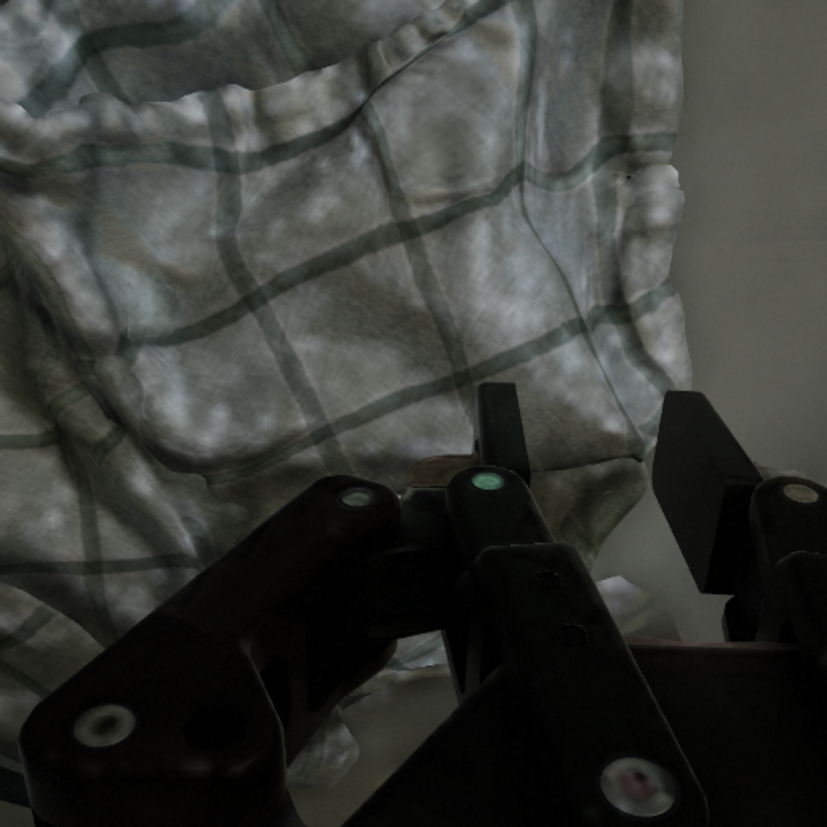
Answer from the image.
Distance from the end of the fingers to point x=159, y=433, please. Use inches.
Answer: It measures 3.8 inches.
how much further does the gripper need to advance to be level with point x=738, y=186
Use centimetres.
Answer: That'd be 4.9 centimetres.
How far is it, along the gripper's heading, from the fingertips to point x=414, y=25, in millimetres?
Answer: 26 millimetres along the approach axis.
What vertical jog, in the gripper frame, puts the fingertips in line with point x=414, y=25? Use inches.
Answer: You'd move 2.9 inches up.
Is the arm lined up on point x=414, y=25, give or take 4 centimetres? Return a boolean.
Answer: false
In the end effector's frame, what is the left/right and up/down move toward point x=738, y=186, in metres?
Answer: It's 0.040 metres to the right and 0.038 metres up.
